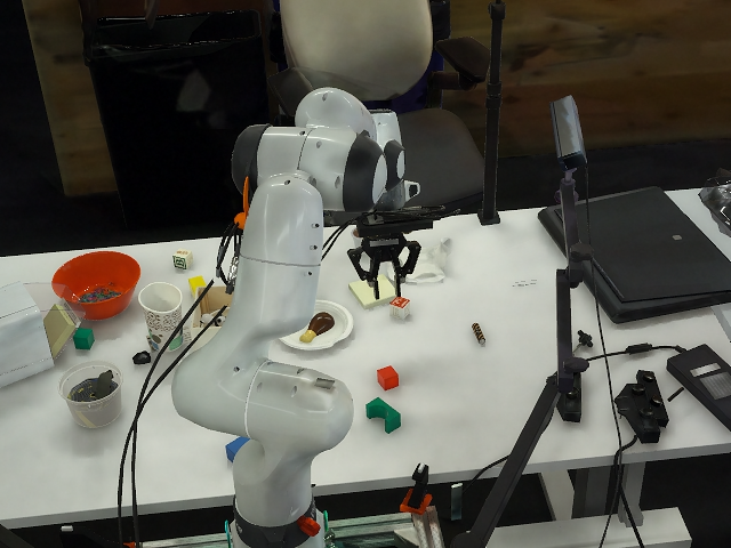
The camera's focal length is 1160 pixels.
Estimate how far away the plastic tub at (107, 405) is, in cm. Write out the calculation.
Actual size: about 12.3 cm
Edges: (80, 363), (110, 422)
Apparent size = sqrt((110 - 80)^2 + (422 - 363)^2) = 66 px
Depth = focal length * actual size / apparent size = 1160 * 12.3 / 66 = 216.2 cm
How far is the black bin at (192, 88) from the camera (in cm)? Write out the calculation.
Actual size: about 70.3 cm
Edges: (169, 14), (189, 224)
Apparent size = sqrt((189 - 169)^2 + (224 - 14)^2) = 211 px
Depth = focal length * actual size / apparent size = 1160 * 70.3 / 211 = 386.5 cm
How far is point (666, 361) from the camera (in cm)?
216.3
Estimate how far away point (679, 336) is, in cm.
222.0
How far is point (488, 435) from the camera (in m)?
2.022
